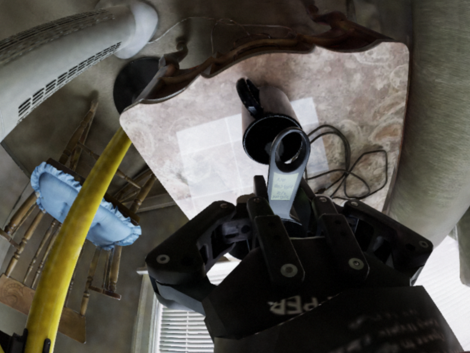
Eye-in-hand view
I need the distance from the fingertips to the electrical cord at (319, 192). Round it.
36 centimeters
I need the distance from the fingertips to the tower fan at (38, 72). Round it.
44 centimeters
